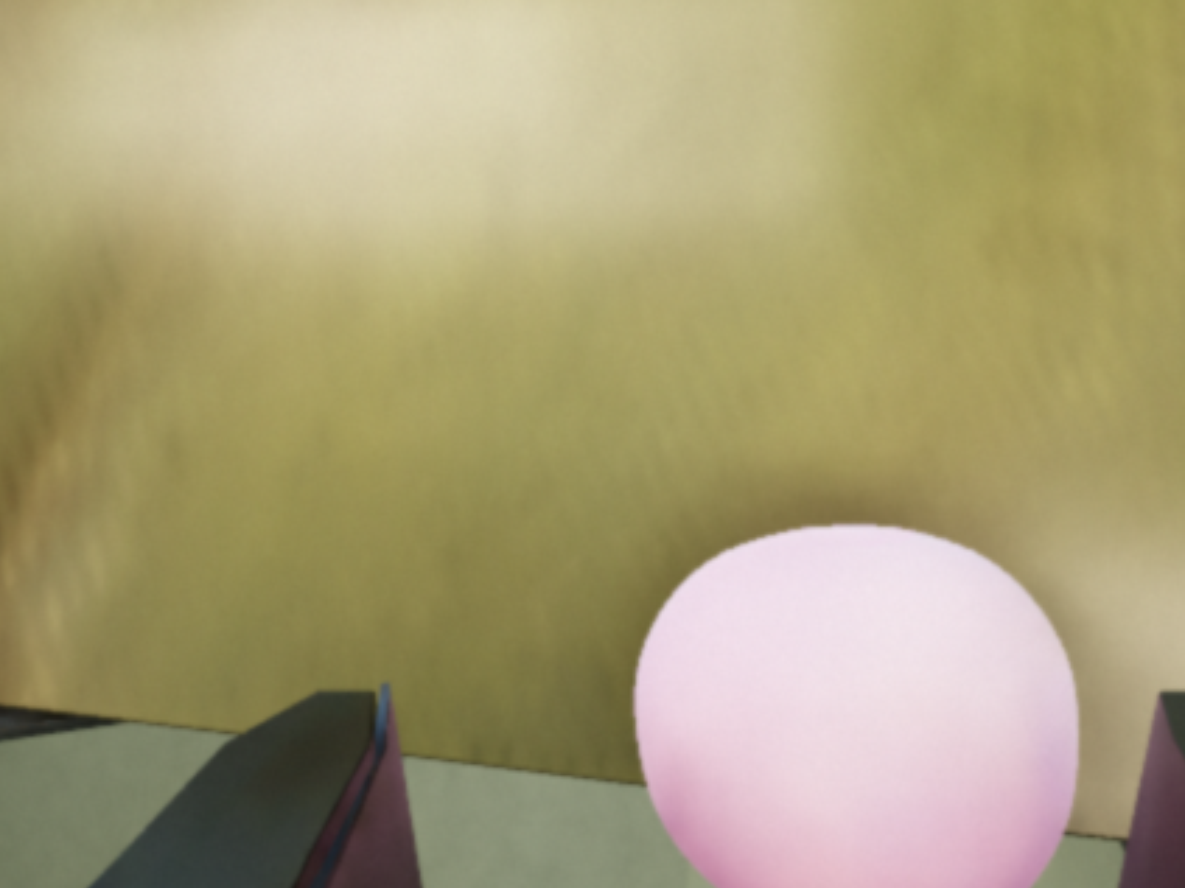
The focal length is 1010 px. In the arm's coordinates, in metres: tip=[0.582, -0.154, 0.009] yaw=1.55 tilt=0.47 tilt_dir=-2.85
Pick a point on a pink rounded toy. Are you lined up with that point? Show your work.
Pink rounded toy: at (923, 670)
Spot straight below the gripper: (785, 795)
Offset right in the picture ≈ 0.011 m
Offset up in the picture ≈ 0.009 m
Picture right, in the arm's axes = (cos(yaw), sin(yaw)) = (cos(1.55), sin(1.55)) = (0.021, 1.000)
Picture up, in the arm's axes = (-sin(yaw), cos(yaw)) = (-1.000, 0.021)
Move = offset right · picture right + offset up · picture up = 0.011 · (0.021, 1.000) + 0.009 · (-1.000, 0.021) = (-0.009, 0.011) m
Target = tip + move = (0.582, -0.154) + (-0.009, 0.011) = (0.573, -0.143) m
Length of the move = √((-0.009)² + 0.011²) = 0.014 m
Lined up (within 0.02 m)? 0.014 < 0.02, so yes
